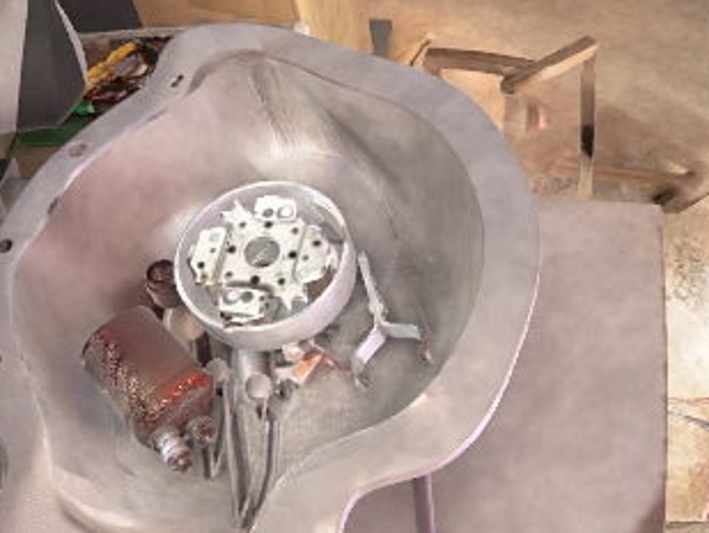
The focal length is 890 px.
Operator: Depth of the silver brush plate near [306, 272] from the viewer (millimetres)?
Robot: roughly 583 mm
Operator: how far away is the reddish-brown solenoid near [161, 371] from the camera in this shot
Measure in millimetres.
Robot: roughly 542 mm
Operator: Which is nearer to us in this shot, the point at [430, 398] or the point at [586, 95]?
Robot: the point at [430, 398]
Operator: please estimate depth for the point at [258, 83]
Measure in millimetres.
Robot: roughly 653 mm
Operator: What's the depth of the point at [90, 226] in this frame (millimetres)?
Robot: roughly 621 mm
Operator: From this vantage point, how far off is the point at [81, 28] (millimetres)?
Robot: roughly 1199 mm
